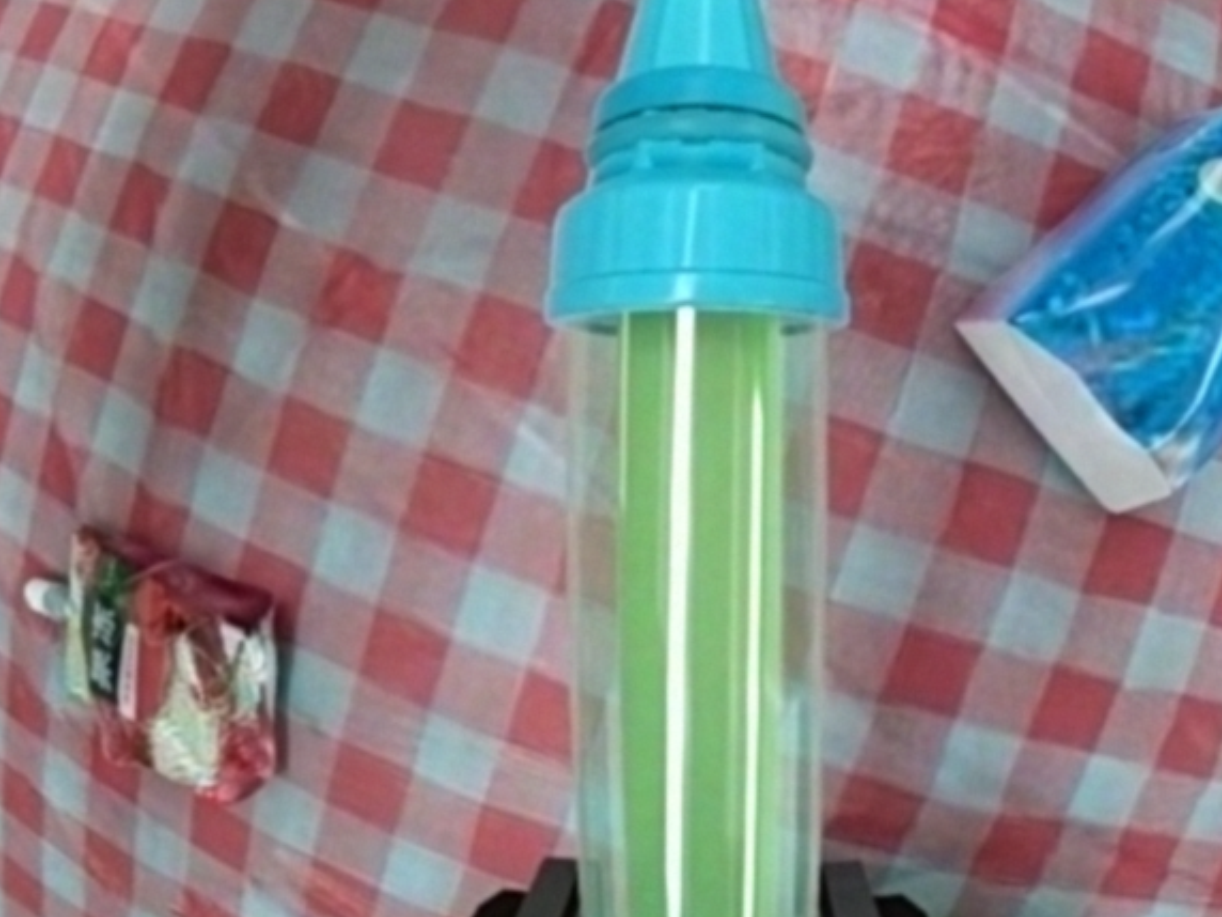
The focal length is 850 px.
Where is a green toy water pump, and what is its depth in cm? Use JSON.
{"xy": [699, 516], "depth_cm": 7.4}
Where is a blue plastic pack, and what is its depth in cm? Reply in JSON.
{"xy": [1214, 291], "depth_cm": 23.1}
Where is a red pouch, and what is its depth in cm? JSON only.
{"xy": [186, 689], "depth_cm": 24.9}
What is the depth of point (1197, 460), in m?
0.243
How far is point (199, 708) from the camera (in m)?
0.249
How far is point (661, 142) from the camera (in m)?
0.080
